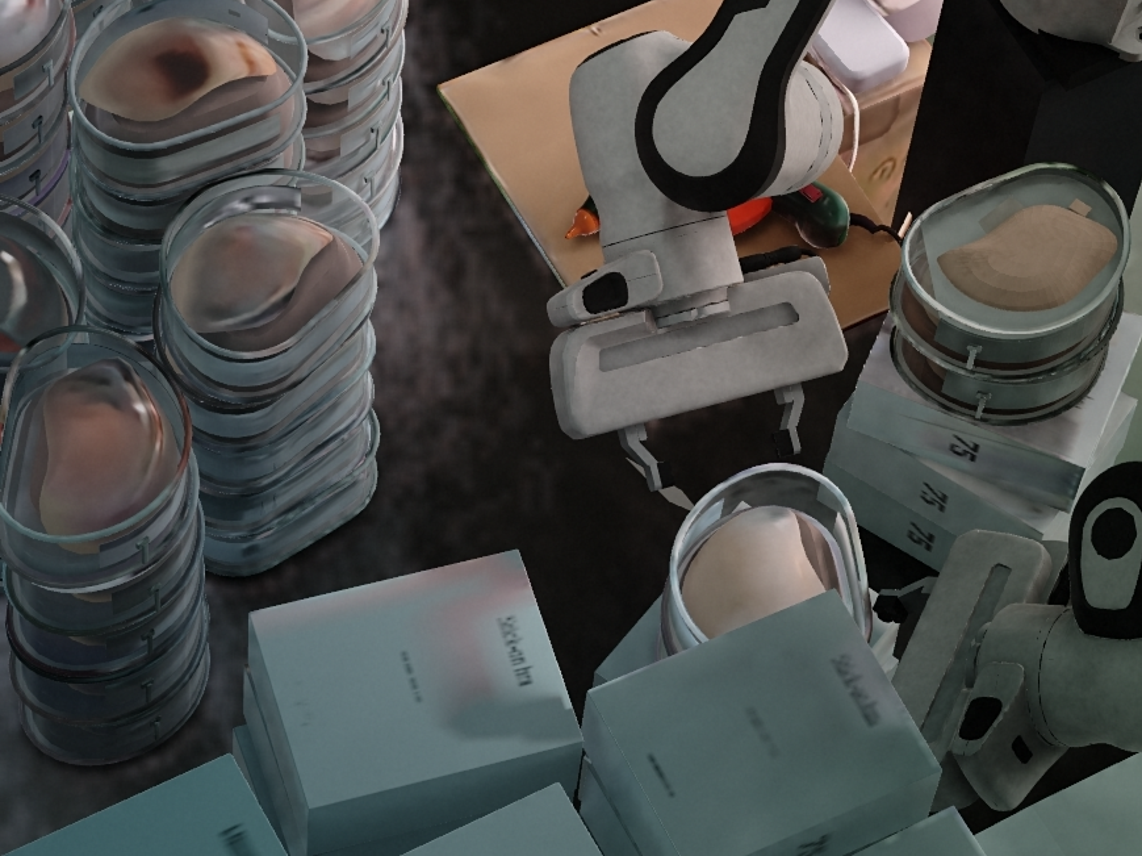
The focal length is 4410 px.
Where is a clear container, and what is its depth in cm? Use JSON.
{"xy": [967, 272], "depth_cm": 299.5}
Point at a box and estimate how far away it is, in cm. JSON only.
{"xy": [900, 420], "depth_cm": 310.6}
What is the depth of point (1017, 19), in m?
3.487
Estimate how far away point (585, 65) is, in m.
2.953
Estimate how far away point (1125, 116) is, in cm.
360.8
